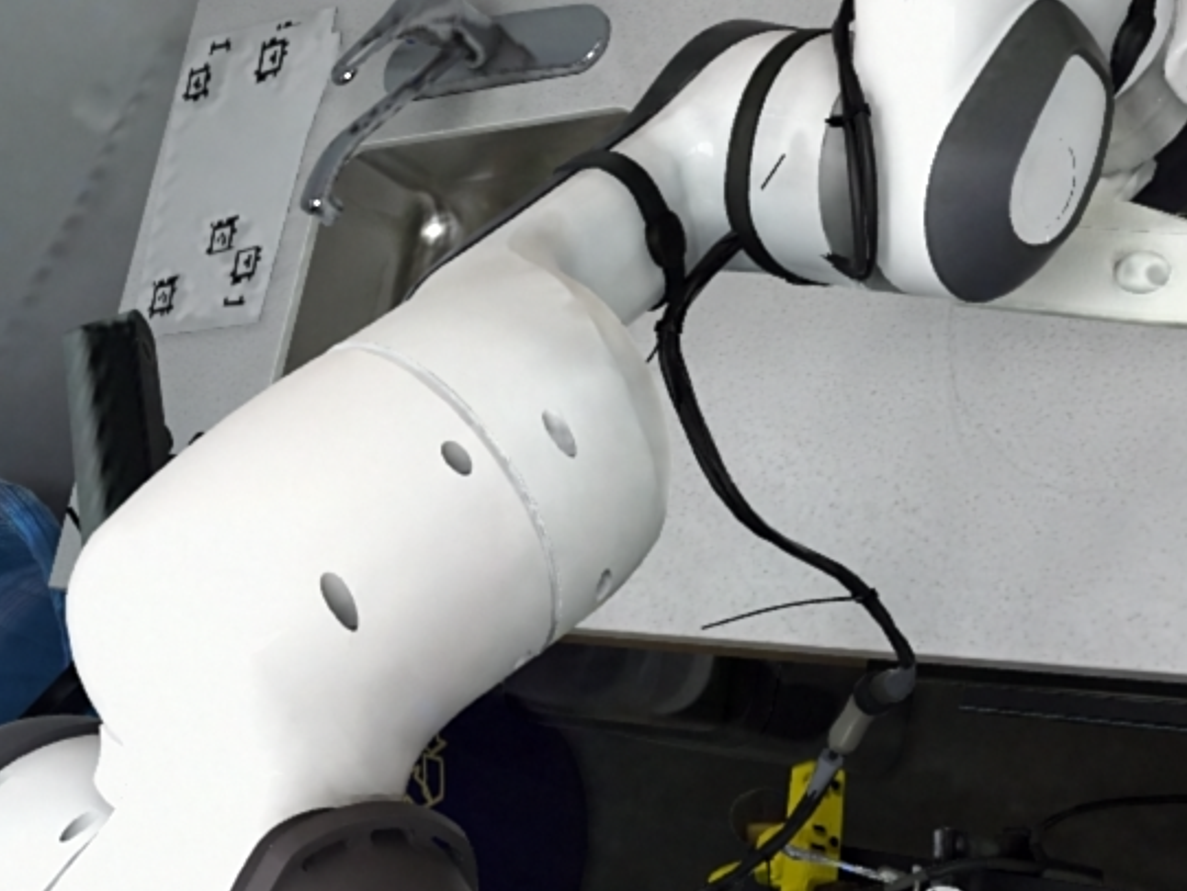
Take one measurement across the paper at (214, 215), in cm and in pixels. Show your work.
Physical size ≈ 31.2 cm
Edges: (180, 333), (272, 22)
Apparent size = √((272 − 180)² + (333 − 22)²) = 324 px
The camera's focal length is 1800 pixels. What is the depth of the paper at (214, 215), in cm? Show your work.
Depth = focal length × physical size ÷ apparent size = 1800 × 31.2 ÷ 324 = 173.3 cm
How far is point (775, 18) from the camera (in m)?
1.335
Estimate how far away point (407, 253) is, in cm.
170.4
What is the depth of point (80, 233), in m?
1.967
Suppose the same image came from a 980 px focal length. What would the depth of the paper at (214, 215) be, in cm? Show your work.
Depth = focal length × physical size ÷ apparent size = 980 × 31.2 ÷ 324 = 94.4 cm
